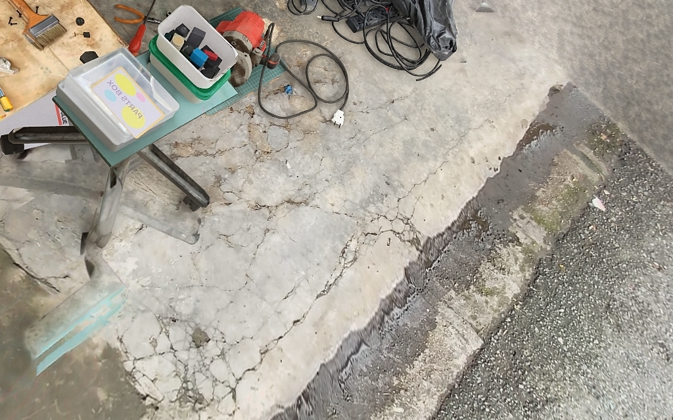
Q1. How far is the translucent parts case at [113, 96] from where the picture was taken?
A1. 6.0 feet

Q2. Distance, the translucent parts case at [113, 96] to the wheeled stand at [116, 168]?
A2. 1.2 feet

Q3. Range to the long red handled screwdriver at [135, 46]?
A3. 7.9 feet

